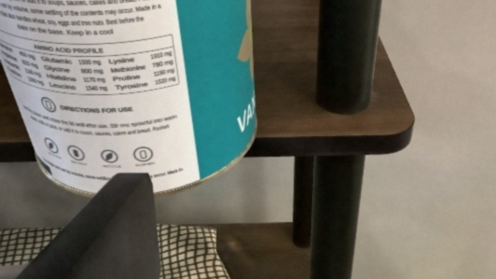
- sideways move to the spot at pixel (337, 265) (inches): right: 0.7
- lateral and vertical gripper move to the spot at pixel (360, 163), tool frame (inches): right: 1.1; down: 2.0
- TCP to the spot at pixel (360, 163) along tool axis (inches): 6.8
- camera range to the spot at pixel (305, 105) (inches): 10.2
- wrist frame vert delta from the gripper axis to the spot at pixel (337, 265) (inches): down: 5.0
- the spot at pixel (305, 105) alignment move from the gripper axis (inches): left: 0.2; down: 0.6
